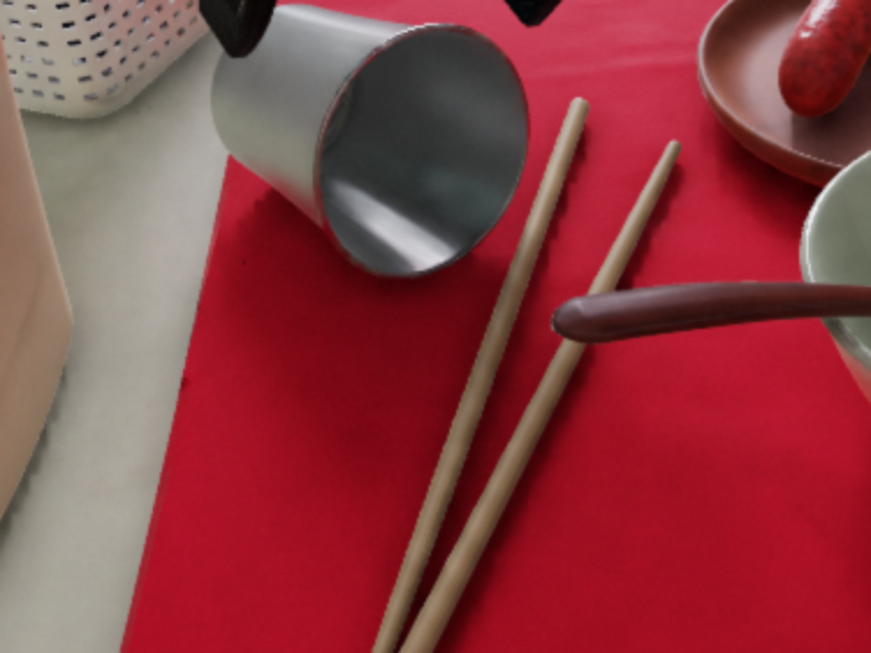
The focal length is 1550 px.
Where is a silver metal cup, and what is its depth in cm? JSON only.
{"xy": [457, 123], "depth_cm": 49.3}
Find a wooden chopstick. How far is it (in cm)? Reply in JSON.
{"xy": [559, 158], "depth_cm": 50.3}
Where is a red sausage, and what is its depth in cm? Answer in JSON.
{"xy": [844, 17], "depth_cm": 50.6}
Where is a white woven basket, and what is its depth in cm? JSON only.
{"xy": [84, 91], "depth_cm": 55.5}
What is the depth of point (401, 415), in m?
0.42
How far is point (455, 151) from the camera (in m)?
0.49
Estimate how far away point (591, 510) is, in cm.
39.1
